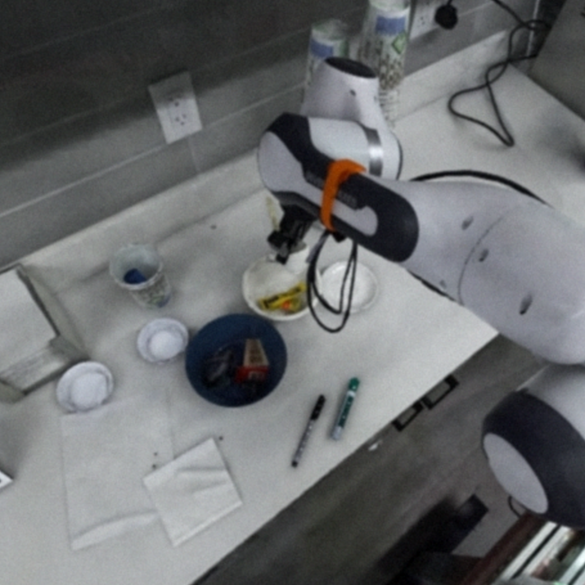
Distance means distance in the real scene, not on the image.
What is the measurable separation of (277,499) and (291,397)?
0.177m

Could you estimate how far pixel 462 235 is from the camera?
35.5 centimetres

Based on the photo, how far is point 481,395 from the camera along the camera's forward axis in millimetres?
1654

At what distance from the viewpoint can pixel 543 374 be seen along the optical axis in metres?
0.337

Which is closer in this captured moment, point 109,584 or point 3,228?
point 109,584

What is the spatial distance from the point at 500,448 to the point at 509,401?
3.7 cm

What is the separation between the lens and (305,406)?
793mm

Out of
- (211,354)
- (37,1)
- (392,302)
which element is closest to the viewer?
(37,1)

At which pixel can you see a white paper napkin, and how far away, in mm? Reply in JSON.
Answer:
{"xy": [130, 449], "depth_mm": 759}

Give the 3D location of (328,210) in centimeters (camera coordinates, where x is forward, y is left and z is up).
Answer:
(44.1, -3.7, 8.1)

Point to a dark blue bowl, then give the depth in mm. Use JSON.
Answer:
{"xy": [238, 327], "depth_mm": 834}

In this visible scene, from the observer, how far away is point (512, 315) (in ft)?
1.049

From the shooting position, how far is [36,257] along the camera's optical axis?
0.832m

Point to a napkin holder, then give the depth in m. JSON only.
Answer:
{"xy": [68, 342], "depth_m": 0.773}

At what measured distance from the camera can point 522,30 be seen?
4.014 feet

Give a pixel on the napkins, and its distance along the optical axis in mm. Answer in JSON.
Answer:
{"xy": [13, 304], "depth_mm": 789}

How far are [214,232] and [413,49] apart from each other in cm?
63.2

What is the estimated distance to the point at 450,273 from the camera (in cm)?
36.9

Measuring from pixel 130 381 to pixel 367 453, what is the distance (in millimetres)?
1023

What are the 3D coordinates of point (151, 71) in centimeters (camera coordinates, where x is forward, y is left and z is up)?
(72.3, 21.3, 33.6)

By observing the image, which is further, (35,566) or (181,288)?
(181,288)
